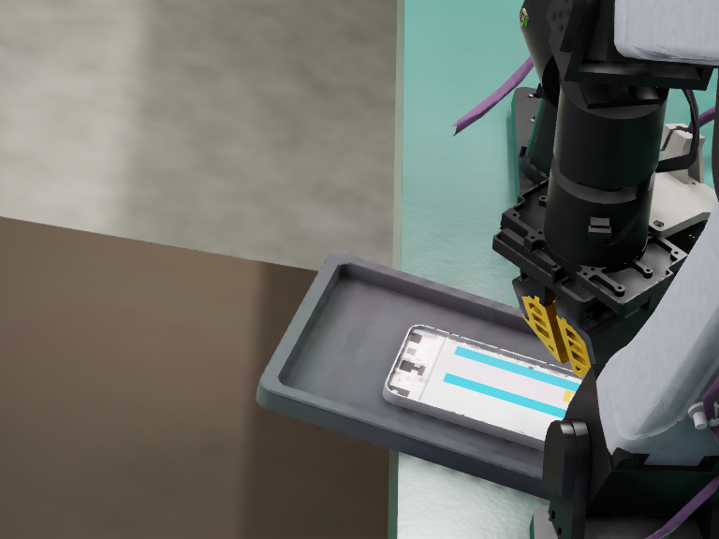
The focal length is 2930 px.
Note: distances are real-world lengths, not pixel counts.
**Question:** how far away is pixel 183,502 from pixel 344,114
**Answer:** around 1.49 metres

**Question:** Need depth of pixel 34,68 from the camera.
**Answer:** around 3.40 metres

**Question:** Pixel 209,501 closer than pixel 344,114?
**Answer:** yep

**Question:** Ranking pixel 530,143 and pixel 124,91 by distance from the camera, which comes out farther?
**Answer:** pixel 124,91

